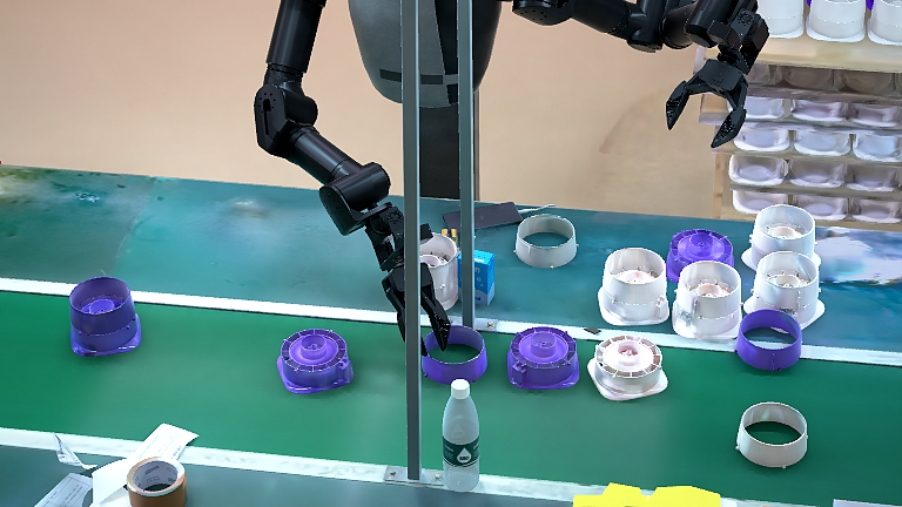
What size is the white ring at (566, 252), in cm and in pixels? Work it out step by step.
Real span ≈ 13.0 cm
Edges: (516, 235), (577, 247)
Span in pixels = √((577 - 516)² + (247 - 235)²) = 62 px
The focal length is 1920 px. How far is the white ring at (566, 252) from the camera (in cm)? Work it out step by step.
Depth = focal length × real span / span in pixels = 1920 × 13.0 / 62 = 402.6 cm
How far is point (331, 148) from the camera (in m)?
3.726
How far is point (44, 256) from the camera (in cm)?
398.9
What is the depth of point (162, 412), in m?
3.601
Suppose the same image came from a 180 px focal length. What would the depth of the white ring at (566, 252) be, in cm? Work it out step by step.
Depth = focal length × real span / span in pixels = 180 × 13.0 / 62 = 37.7 cm
